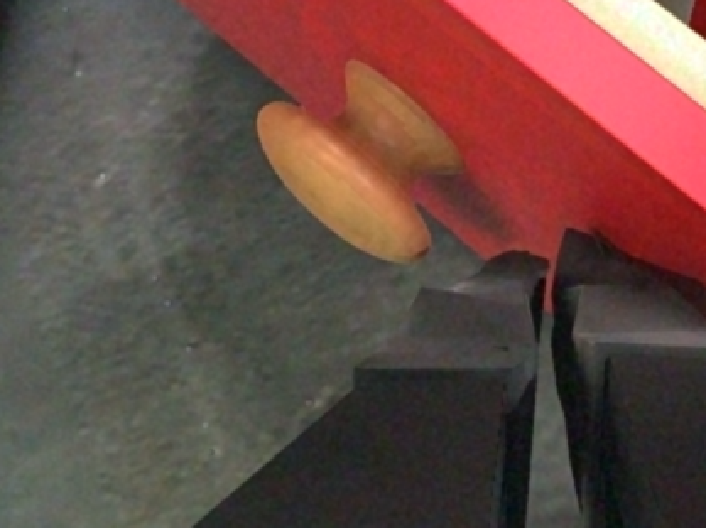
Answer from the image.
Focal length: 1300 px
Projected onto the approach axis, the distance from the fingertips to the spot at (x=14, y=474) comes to 0.027 m.
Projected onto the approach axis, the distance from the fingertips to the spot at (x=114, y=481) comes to 0.026 m.
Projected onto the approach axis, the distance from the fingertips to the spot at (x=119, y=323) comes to 0.046 m.
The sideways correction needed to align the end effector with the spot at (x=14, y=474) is 0.078 m to the left.
